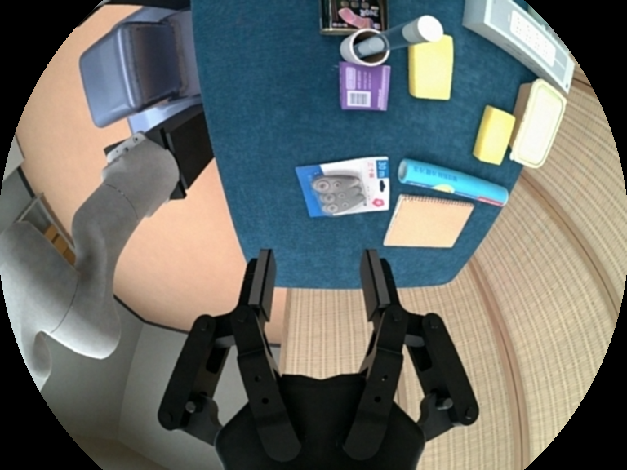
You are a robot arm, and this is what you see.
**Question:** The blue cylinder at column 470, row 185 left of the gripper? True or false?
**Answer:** false

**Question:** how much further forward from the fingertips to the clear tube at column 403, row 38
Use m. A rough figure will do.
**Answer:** Estimated 0.10 metres.

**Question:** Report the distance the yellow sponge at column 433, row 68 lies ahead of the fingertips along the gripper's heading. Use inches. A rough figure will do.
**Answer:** About 10 inches, forward only.

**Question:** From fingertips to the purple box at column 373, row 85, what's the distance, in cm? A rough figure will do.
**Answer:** approx 26 centimetres

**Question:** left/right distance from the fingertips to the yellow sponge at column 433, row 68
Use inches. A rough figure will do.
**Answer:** Around 7 inches right.

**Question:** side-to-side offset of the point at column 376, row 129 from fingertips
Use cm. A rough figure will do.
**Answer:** Close to 11 centimetres right.

